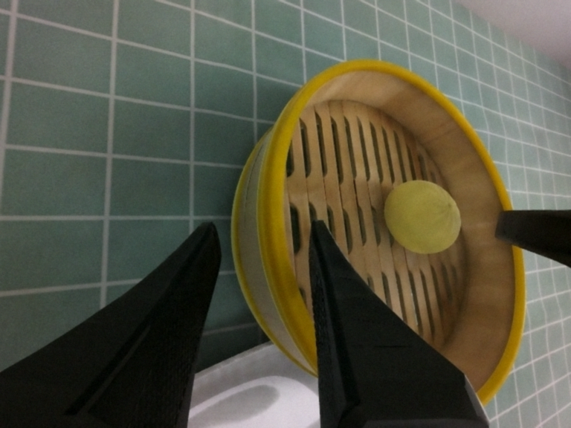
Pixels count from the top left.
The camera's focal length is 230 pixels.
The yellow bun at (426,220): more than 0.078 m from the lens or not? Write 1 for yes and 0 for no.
1
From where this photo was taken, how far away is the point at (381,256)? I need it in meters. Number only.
0.172
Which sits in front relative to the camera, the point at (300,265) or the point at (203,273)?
point at (203,273)
